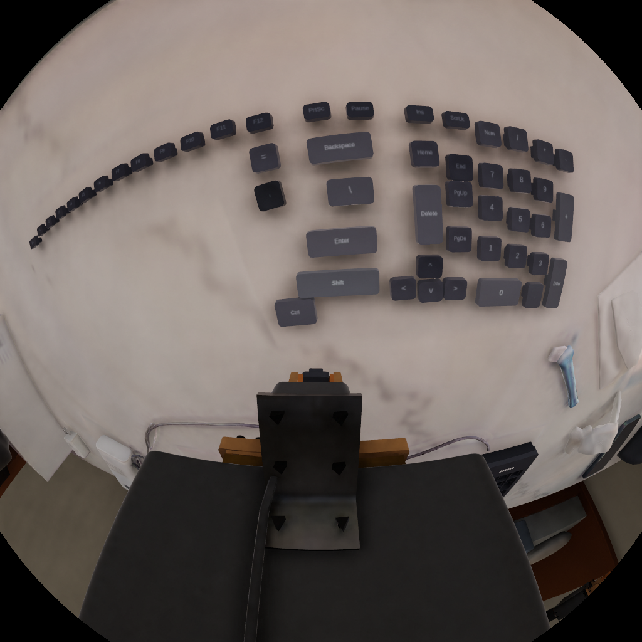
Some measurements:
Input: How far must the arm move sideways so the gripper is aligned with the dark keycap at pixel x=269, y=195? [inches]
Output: Close to 1.0 in to the left.
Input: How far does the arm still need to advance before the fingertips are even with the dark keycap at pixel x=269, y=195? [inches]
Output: 1.2 in from the fingertips.
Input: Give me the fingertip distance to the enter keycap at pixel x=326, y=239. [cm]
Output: The enter keycap at pixel x=326, y=239 is 8.3 cm away.
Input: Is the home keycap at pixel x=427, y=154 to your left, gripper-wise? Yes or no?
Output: no
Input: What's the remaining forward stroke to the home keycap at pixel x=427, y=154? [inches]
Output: Around 1.0 in forward.
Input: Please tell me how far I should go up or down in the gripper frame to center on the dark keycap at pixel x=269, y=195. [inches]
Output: Shift 4.1 in up.
